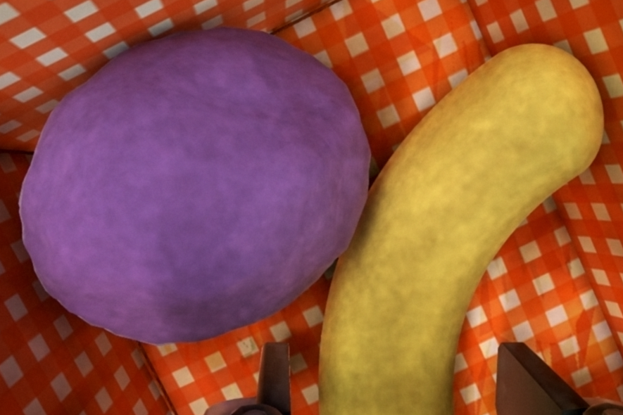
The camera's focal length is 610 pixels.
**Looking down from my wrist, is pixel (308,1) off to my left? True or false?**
true

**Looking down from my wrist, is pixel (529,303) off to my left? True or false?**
false

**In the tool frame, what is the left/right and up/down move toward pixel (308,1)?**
left 23 millimetres; up 98 millimetres

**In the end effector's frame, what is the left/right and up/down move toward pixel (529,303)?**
right 43 millimetres; up 15 millimetres

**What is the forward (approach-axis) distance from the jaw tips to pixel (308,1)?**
approx. 6 millimetres

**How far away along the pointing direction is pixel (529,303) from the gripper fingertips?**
approx. 14 millimetres

